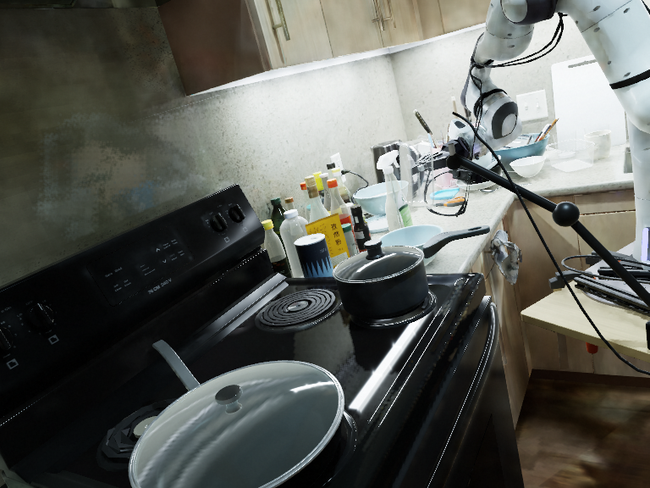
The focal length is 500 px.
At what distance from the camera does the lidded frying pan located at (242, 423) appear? Maybe 65.2 cm.
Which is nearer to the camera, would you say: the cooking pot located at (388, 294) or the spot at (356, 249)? Pretty sure it's the cooking pot located at (388, 294).
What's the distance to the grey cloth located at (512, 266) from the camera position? Close to 159.5 cm.
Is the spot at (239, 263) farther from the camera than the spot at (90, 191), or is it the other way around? My answer is the spot at (239, 263).
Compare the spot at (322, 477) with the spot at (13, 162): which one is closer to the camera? That's the spot at (322, 477).
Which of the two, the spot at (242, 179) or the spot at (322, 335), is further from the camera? The spot at (242, 179) sits farther back.
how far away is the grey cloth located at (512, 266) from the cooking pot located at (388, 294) That's roughly 78.0 cm.
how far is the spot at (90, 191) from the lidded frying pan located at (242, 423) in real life roughly 69.2 cm
